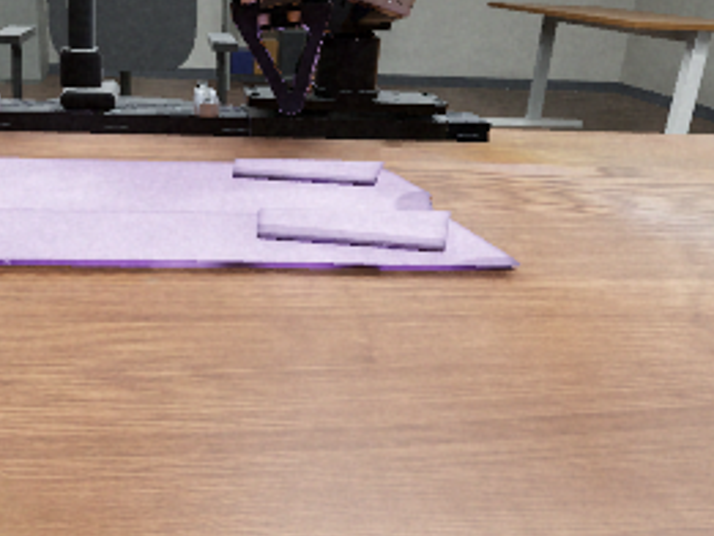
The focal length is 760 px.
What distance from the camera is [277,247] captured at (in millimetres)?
433

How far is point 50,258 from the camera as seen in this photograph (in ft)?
1.28

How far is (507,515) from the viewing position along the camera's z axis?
0.830 feet

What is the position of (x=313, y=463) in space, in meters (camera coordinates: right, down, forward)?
(-0.017, 0.067, 0.265)

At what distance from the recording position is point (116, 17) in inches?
88.89

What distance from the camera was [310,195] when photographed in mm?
552

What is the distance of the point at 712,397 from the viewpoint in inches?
13.46

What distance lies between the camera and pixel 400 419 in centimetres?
29.8

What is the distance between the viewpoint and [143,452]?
259 millimetres

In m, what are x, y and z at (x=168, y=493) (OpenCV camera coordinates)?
(-0.062, 0.073, 0.241)

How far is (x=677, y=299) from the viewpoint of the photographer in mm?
443

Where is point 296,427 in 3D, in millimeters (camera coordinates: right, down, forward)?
(-24, 59, 284)
